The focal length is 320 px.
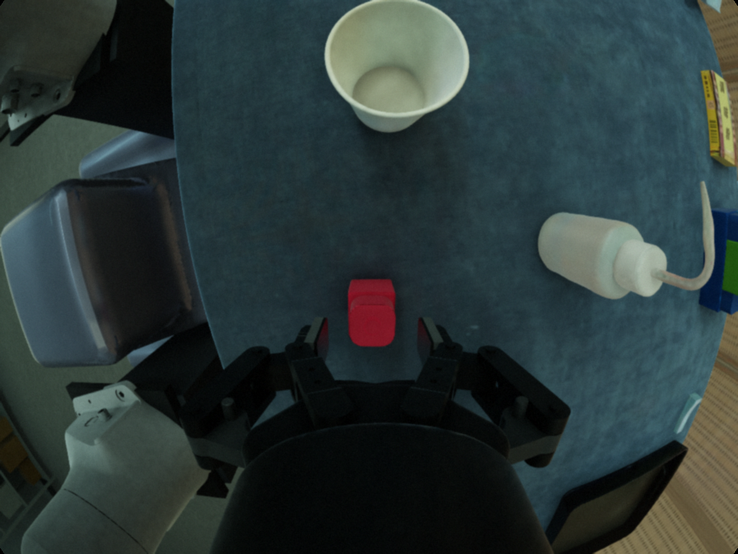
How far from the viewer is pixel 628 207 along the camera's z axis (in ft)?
0.753

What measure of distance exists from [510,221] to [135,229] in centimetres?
40.2

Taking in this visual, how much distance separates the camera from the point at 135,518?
16.2cm

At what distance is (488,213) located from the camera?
233 mm

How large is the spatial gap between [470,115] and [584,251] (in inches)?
5.18

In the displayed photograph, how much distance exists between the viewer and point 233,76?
0.665ft

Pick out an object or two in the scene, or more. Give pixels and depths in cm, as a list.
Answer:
- black tray (601, 506): 34.9 cm
- white paper cup (418, 60): 17.9 cm
- red block (372, 318): 19.2 cm
- white wash bottle (588, 238): 17.2 cm

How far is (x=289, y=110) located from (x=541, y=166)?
20.6 centimetres

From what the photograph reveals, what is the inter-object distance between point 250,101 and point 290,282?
0.490 feet

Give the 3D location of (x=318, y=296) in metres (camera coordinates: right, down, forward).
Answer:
(-0.040, 0.016, 0.248)

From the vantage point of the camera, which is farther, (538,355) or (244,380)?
(538,355)

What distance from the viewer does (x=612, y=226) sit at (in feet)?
0.518

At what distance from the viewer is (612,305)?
0.833 ft

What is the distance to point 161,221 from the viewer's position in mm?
360

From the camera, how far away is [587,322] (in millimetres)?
257

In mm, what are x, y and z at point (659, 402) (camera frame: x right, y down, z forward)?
(422, 183, 294)

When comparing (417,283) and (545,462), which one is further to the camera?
(417,283)

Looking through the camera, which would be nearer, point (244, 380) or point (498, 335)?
point (244, 380)
